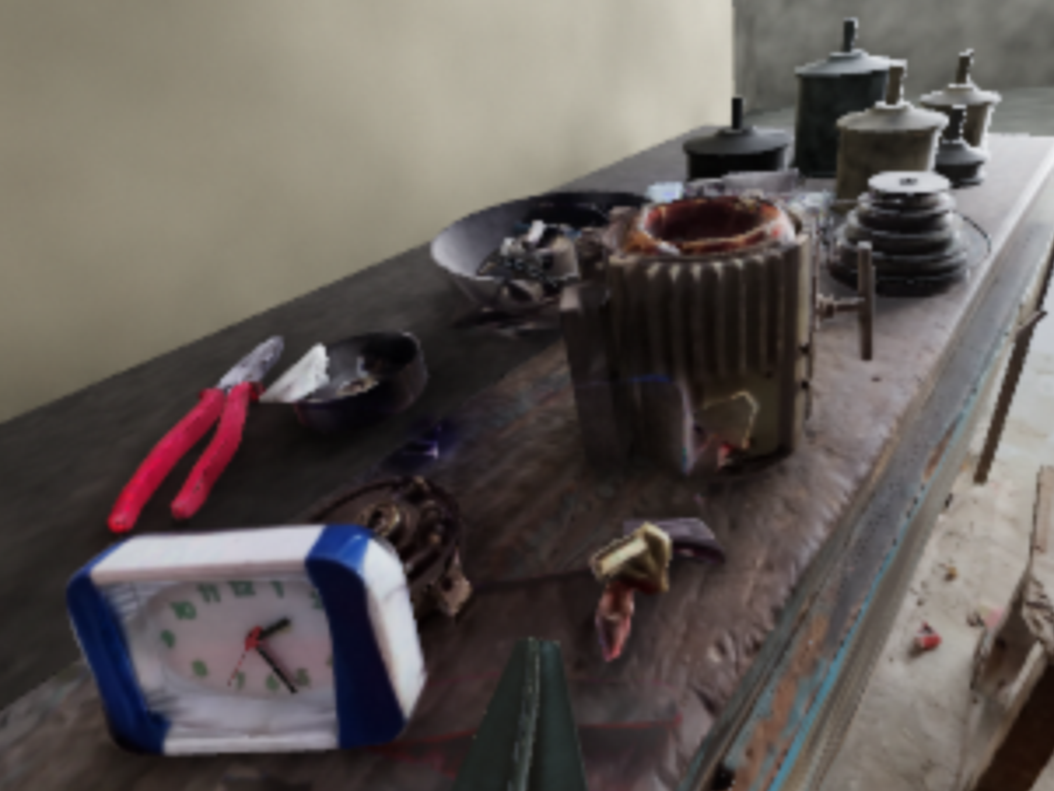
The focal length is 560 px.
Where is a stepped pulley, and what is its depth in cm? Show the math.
Pixel: (919, 243)
Edge pixels: (899, 171), (899, 296)
Span in pixels = 296 - 171 = 125 px
Actual span ≈ 10.7 cm
Depth = focal length * actual span / span in pixels = 560 * 10.7 / 125 = 47.9 cm
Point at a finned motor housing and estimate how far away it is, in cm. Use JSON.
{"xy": [730, 365], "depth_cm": 28.2}
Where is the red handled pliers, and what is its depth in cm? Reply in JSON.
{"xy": [124, 516], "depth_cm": 33.7}
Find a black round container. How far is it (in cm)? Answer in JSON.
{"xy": [362, 400], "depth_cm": 38.3}
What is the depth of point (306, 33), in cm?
61.2
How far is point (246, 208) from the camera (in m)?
0.595
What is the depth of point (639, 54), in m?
1.108
